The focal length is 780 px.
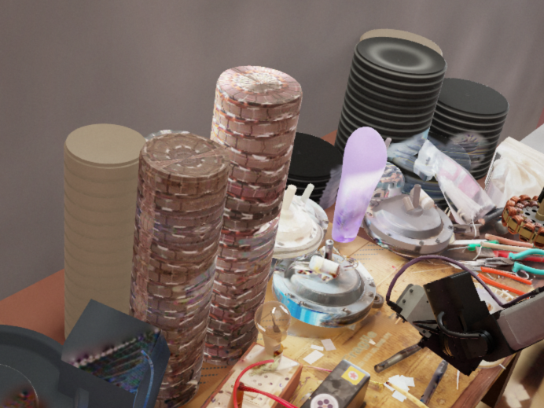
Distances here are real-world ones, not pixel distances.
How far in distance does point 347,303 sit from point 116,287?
15.84 inches

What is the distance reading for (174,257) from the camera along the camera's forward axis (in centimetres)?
101.0

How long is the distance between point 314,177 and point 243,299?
0.492 metres

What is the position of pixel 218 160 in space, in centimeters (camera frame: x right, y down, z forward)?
(-6.8, -5.5, 99.2)

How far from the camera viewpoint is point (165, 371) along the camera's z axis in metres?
1.119

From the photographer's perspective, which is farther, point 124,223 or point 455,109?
point 455,109

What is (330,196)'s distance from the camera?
5.482ft

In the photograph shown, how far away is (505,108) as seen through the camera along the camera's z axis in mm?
1821

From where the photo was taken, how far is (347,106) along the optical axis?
1.705m

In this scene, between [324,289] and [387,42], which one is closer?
[324,289]

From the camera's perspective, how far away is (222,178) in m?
0.977

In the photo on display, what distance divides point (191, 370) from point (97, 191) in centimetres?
30.0

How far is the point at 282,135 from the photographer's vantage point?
103.7cm

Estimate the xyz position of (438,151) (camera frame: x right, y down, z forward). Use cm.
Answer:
(36.7, -11.6, 172.7)

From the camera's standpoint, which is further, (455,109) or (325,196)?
(455,109)

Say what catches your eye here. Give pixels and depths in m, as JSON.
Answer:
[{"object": "grey fan motor", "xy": [320, 289], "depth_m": 1.337}, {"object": "copper wound stator", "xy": [523, 222], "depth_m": 1.331}]

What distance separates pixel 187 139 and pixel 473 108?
96.4 cm

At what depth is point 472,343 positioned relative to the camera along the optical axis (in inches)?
42.13
